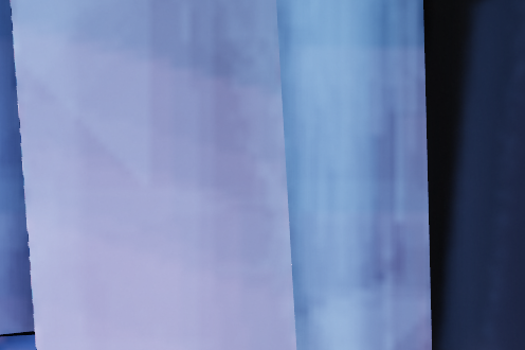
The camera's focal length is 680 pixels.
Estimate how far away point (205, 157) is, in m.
0.082
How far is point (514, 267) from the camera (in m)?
0.090
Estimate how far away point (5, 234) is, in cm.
10.1
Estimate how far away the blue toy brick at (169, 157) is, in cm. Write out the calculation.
Actual span ≈ 3.1 cm
Endpoints: (22, 169), (284, 149)
Span in pixels = sqrt((284 - 22)^2 + (169 - 149)^2) = 263 px
Distance = focal length * actual span / span in pixels = 680 * 3.1 / 263 = 8.0 cm
